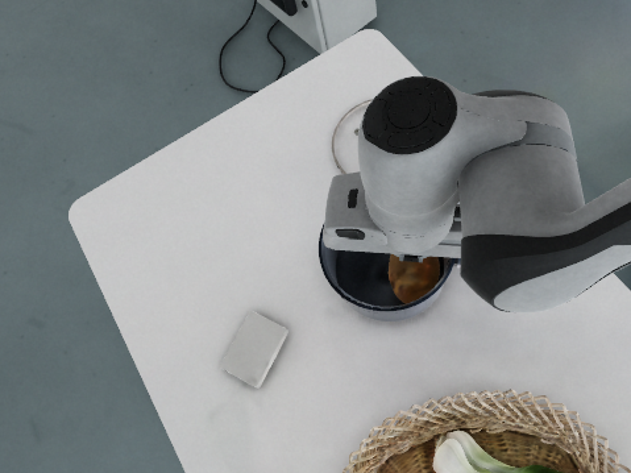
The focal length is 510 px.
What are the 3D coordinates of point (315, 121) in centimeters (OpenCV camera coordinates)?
(0.1, -18.6, 82.9)

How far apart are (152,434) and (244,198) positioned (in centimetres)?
93.5

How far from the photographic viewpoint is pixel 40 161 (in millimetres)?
1879

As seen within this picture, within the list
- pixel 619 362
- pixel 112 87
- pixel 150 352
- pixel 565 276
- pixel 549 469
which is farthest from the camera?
pixel 112 87

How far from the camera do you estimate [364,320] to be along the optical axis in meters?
0.686

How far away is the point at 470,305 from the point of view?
669mm

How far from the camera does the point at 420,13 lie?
73.27 inches

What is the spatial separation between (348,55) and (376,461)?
636mm

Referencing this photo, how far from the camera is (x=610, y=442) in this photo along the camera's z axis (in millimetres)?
578

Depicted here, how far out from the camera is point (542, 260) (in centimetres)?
33.9

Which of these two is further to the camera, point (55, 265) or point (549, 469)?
point (55, 265)

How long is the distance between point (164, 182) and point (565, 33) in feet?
5.075

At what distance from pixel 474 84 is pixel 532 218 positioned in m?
1.489

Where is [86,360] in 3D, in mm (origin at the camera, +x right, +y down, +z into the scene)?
(-673, 365, 1547)

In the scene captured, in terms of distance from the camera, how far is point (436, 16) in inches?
72.60

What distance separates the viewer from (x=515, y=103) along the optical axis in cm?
39.1

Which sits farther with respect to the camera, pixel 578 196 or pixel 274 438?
pixel 274 438
